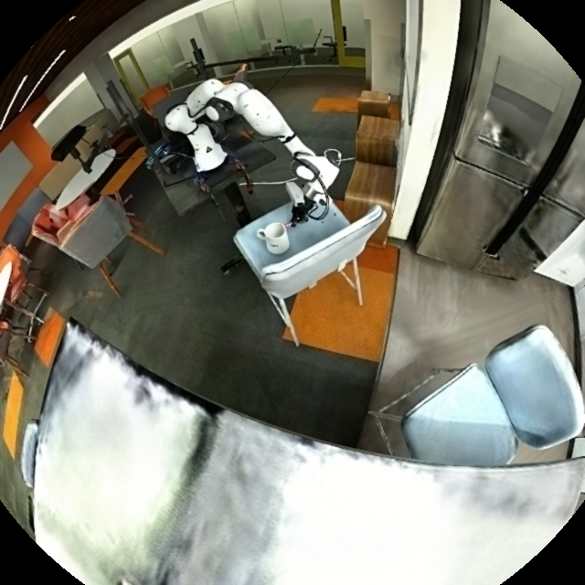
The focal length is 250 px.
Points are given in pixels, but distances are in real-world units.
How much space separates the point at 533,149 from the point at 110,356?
174.9 cm

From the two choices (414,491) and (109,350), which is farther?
(109,350)

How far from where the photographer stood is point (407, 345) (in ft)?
4.510

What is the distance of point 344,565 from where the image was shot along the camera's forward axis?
0.920ft

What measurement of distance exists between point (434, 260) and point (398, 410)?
42.26 inches

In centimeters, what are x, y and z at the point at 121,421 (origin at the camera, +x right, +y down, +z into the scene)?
(-45.4, 34.3, 48.1)

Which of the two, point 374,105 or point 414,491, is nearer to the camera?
point 414,491

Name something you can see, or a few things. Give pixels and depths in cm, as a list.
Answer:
- armchair (90,237): 132.3 cm
- pale blue chair (313,249): 68.0 cm

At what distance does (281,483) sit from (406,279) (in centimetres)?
149.0

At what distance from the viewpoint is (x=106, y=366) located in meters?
0.557

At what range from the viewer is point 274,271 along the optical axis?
0.683 metres

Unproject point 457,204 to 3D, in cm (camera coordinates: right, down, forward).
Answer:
(88.0, -47.1, 105.6)

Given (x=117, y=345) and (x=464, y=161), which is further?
(x=117, y=345)

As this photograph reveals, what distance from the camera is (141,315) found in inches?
69.23

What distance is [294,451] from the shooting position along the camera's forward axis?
42.0cm

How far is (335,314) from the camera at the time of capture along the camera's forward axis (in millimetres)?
1532

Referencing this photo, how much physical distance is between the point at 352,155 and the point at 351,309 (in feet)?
5.457

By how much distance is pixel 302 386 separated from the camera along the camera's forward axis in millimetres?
1375
